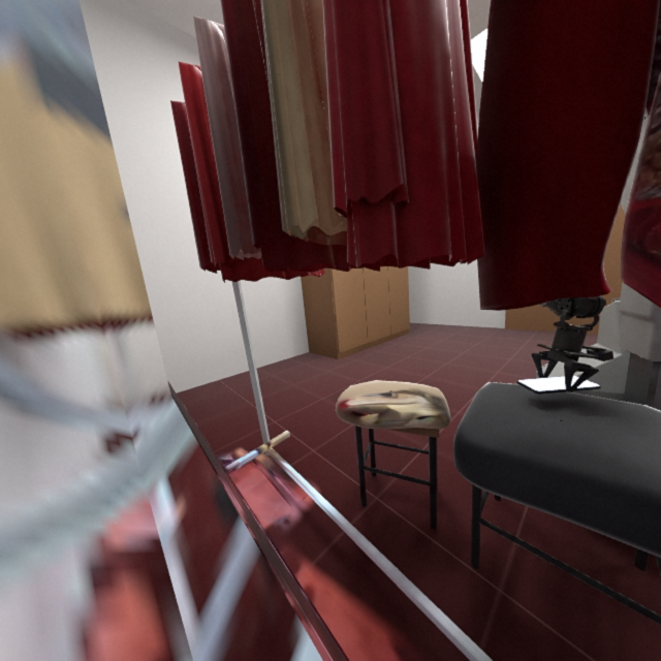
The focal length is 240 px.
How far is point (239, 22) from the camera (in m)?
0.382
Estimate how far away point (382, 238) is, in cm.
27.6
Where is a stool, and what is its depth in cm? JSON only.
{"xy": [432, 454], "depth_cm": 73.4}
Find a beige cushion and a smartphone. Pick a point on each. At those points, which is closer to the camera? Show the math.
Beige cushion: pixel (373, 398), depth ≈ 77.9 cm
Smartphone: pixel (547, 387), depth ≈ 62.3 cm
Compare the depths: 62.3 < 77.9
Closer to the camera: smartphone
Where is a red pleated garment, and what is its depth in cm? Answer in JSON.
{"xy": [421, 53], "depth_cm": 29.3}
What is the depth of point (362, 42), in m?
0.238
